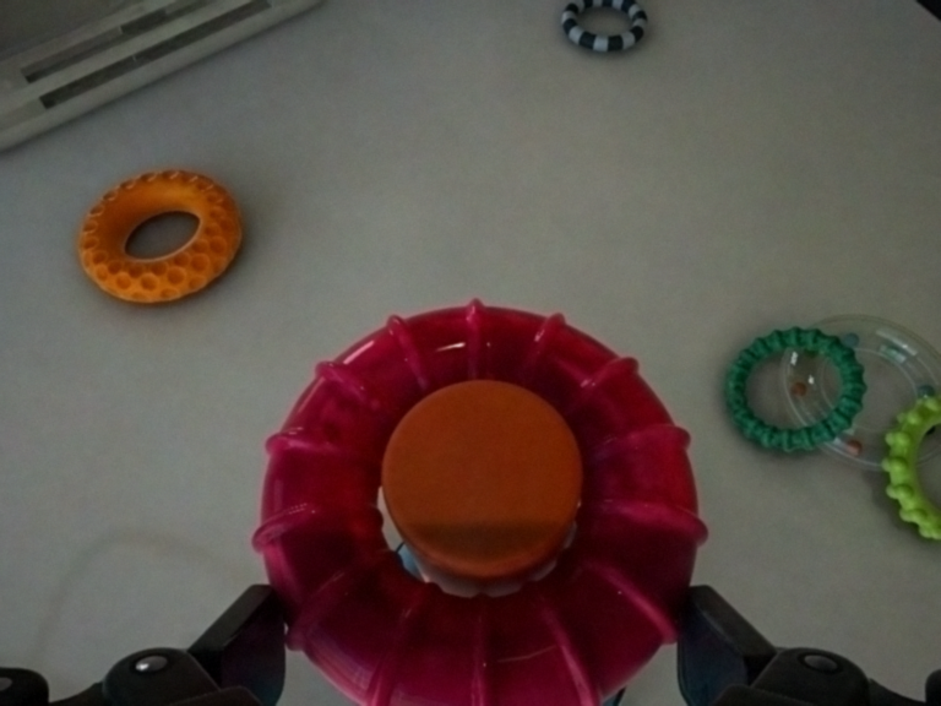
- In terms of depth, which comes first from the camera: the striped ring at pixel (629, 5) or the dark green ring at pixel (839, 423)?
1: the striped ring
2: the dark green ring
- 2
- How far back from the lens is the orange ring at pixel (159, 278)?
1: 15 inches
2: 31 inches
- 1
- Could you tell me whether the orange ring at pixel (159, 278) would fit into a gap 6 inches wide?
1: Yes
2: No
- 1
